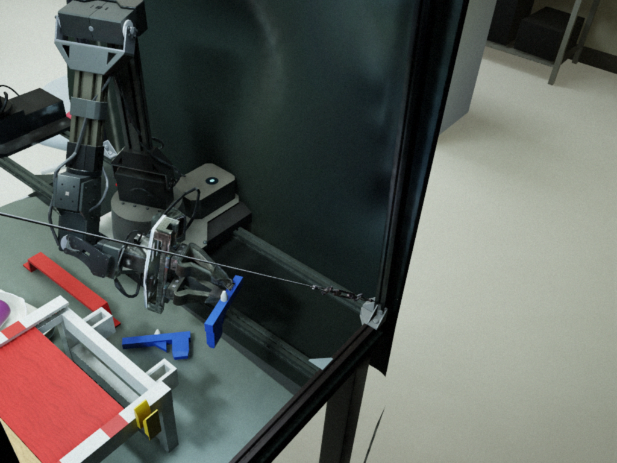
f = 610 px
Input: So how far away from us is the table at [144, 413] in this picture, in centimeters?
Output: Looks like 72.7 centimeters.
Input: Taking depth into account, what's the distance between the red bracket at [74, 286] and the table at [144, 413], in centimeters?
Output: About 37.0 centimeters, straight-line.
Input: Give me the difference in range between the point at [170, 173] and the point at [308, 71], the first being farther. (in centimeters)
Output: 14.8 centimeters behind.
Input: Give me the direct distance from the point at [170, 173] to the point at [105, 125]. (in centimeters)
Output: 41.7 centimeters
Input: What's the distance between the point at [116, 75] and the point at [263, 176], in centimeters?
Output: It's about 30.4 centimeters.
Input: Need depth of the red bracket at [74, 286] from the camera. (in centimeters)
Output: 101.6 centimeters.
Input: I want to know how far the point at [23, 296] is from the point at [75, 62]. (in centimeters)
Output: ~44.5 centimeters
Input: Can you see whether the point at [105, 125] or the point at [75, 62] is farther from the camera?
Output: The farther one is the point at [105, 125].
